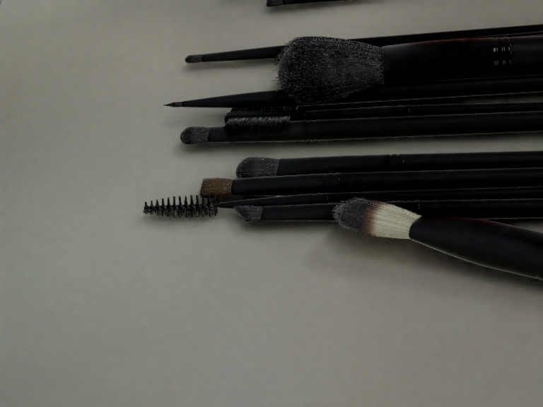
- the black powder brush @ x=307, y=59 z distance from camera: 364 millimeters
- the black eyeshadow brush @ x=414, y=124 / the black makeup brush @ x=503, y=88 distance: 37 millimeters
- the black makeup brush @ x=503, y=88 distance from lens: 360 millimeters
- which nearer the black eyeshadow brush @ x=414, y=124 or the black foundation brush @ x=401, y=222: the black foundation brush
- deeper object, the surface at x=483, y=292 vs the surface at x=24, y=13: the surface at x=24, y=13
